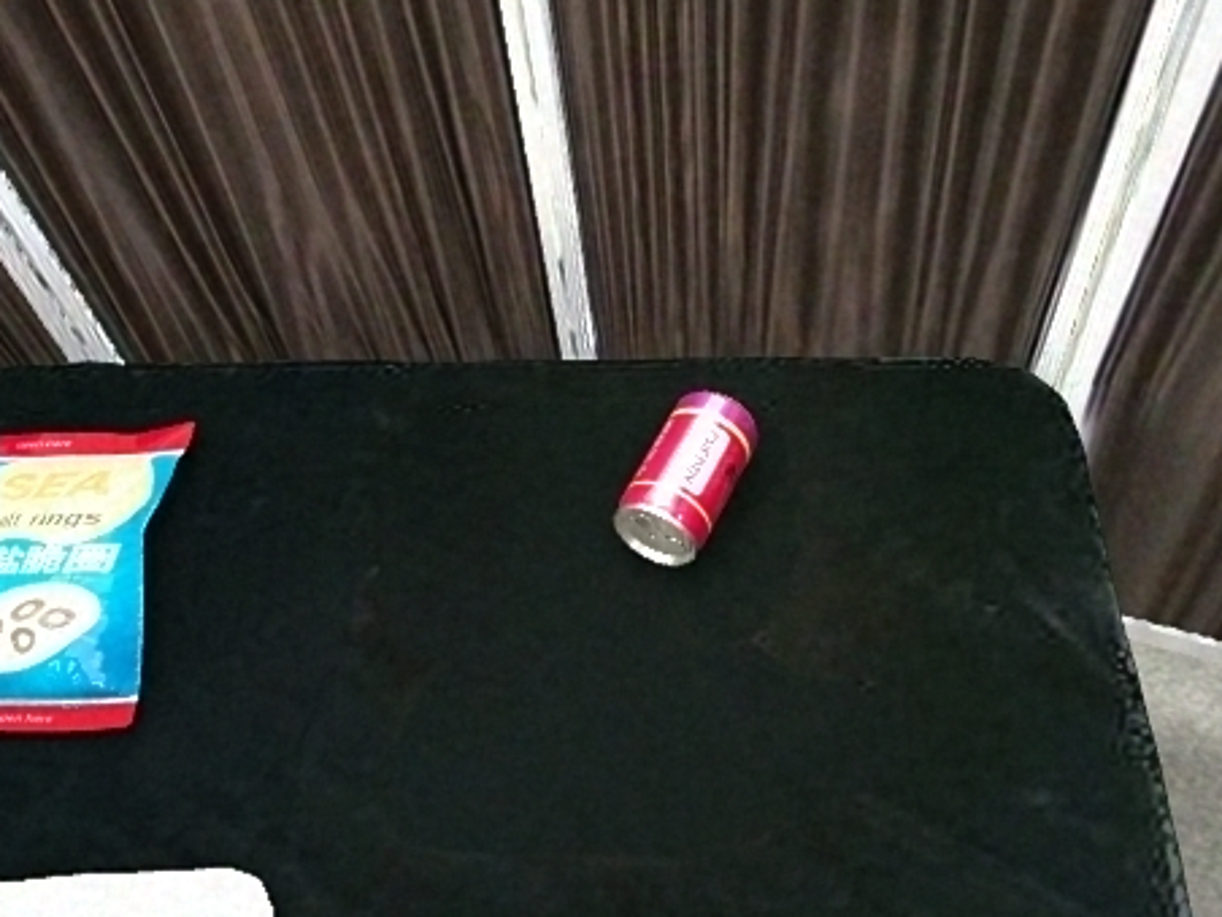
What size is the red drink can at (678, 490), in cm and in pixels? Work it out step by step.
Real size ≈ 10.1 cm
Edge pixels: (643, 556), (730, 397)
Size in pixels = √((730 - 643)² + (556 - 397)²) = 181 px
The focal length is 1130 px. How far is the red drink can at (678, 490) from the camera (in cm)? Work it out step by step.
Depth = focal length × real size / size in pixels = 1130 × 10.1 / 181 = 63.1 cm
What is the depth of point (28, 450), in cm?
69.5
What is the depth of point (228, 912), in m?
0.521
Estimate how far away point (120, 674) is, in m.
0.599
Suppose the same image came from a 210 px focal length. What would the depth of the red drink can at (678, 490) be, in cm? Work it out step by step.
Depth = focal length × real size / size in pixels = 210 × 10.1 / 181 = 11.7 cm
